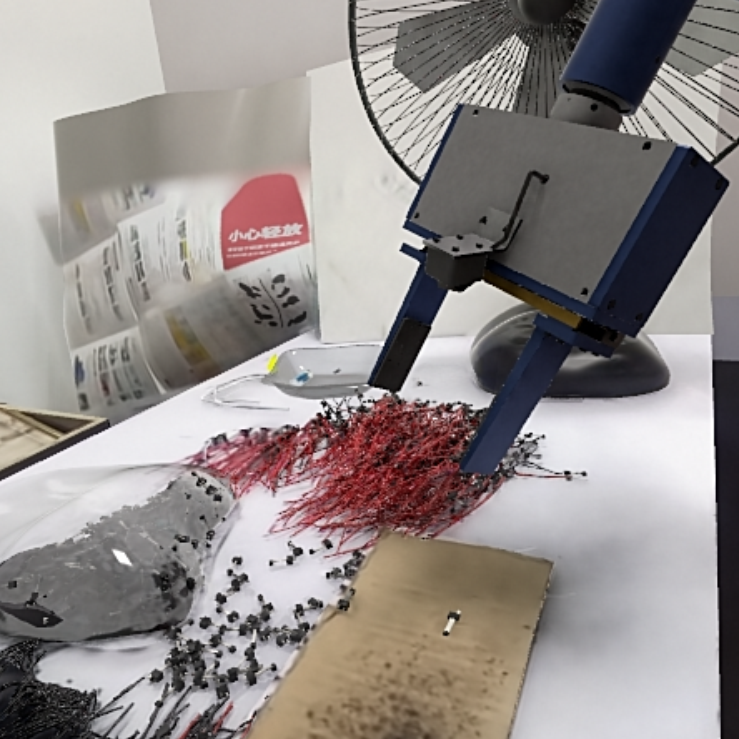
I need to know which of the tan rectangular board at (431, 736) and the loose black components at (180, 671) is farther from the camera. -> loose black components
Range to the surface at (450, 593), in mm? Leave out the unit. -> 353
quick q: the surface at (375, 708) farther from cam than the surface at (631, 376)? -> no
distance camera the surface at (513, 643)
Use mm. Leave out the unit. -> 310
Which is closer: the surface at (646, 287), the surface at (420, 568)? -> surface at (646, 287)
What is the distance between the camera and the surface at (288, 39), in mm? Leave out the unit. -> 1393
